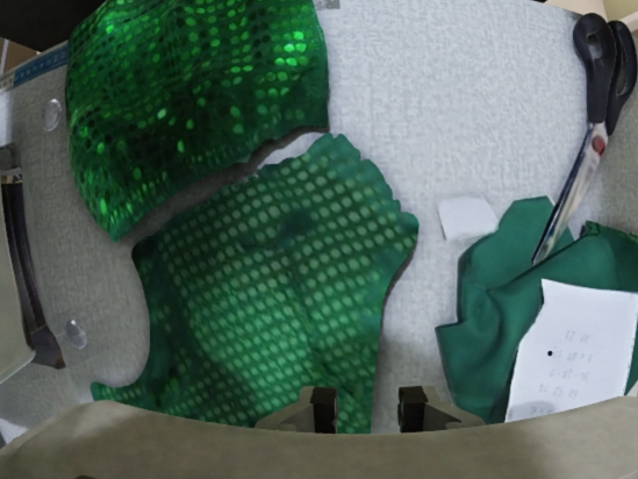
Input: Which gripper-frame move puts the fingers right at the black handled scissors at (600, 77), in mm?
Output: Right: 185 mm; up: 193 mm; forward: 69 mm.
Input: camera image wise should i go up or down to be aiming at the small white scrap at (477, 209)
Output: Up.
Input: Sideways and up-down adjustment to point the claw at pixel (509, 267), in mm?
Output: Right: 103 mm; up: 45 mm.
